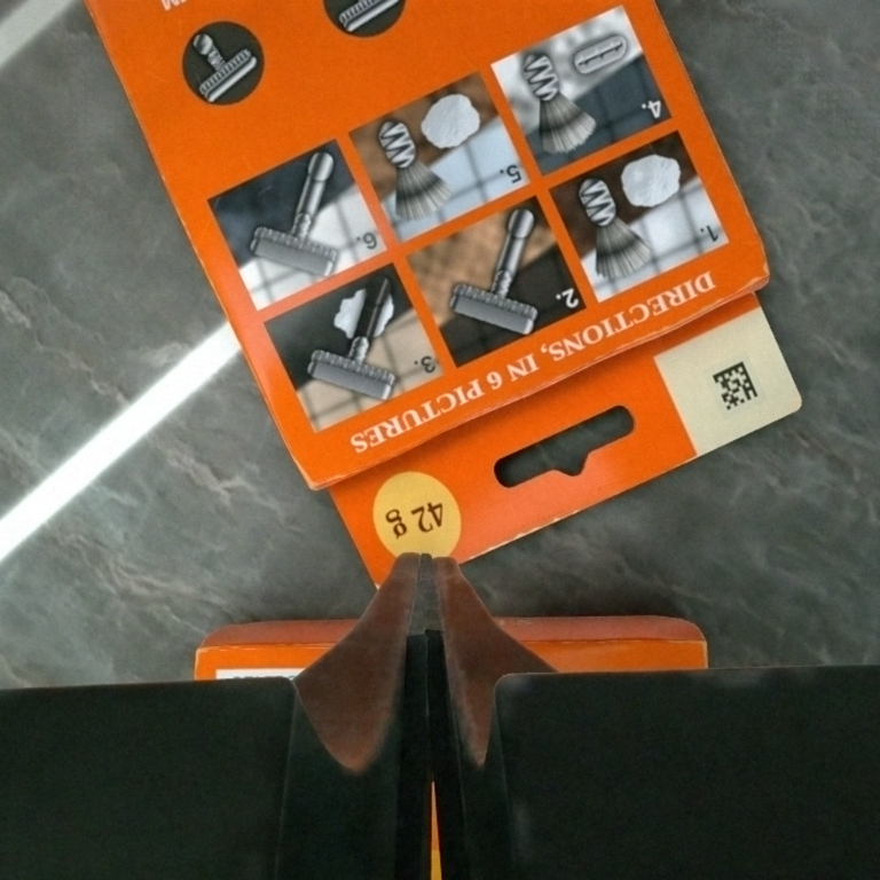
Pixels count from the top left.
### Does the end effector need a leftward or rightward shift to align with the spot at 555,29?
right

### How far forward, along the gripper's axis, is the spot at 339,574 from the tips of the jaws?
approx. 1.3 inches

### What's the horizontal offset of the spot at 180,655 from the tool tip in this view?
2.2 inches to the left

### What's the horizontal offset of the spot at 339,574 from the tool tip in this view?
0.8 inches to the left

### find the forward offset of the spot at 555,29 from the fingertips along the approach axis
approx. 3.7 inches

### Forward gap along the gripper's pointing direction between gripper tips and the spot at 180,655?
approx. 0.8 inches

